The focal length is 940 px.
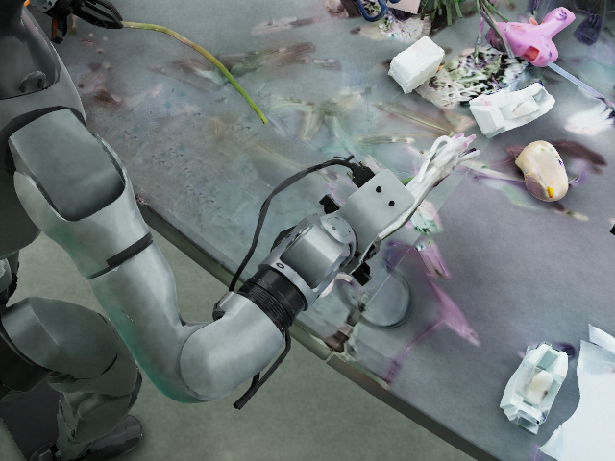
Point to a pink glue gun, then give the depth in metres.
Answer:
(531, 48), 1.313 metres

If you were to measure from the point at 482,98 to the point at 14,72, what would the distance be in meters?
0.70

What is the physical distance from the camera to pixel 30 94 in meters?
0.76

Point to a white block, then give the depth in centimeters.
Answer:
(415, 70), 122.9 centimeters

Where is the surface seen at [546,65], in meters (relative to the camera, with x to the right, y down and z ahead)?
(0.334, -0.231, 1.319)

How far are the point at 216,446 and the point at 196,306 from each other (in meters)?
0.28

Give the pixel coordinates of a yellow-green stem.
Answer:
(217, 65)

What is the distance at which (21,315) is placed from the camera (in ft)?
3.54

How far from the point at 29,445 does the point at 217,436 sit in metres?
0.34

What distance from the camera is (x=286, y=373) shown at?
184.8 cm

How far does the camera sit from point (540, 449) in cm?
103.2

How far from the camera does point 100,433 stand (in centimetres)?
150.3

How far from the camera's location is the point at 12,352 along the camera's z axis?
1064 mm

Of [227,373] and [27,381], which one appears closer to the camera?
[227,373]

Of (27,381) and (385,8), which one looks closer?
(27,381)

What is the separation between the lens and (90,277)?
0.77 m

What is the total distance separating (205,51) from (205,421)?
829 millimetres

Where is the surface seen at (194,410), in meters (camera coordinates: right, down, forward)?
(-0.213, 0.340, 1.777)

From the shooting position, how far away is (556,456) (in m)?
1.03

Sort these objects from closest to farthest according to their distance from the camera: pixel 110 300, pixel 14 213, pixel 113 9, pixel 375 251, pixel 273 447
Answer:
pixel 110 300 → pixel 14 213 → pixel 375 251 → pixel 113 9 → pixel 273 447
